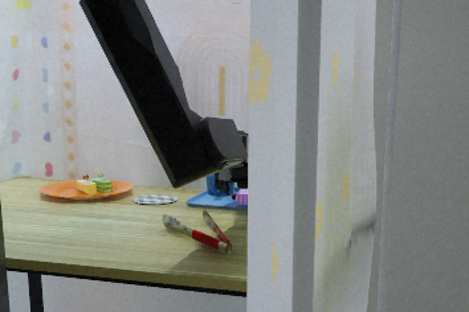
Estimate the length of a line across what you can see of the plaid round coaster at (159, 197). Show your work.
True size ≈ 10.9 cm
Edge pixels: (133, 199), (178, 199)
Size in the image = 178 - 133 = 45 px
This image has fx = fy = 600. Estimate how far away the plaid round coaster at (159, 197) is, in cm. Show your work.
Distance = focal length * true size / size in the image = 600 * 10.9 / 45 = 145.3 cm
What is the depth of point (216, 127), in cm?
101.2
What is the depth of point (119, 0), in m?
0.92
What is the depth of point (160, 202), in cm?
144.9
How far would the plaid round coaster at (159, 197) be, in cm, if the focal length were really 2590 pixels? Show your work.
Distance = focal length * true size / size in the image = 2590 * 10.9 / 45 = 627.4 cm
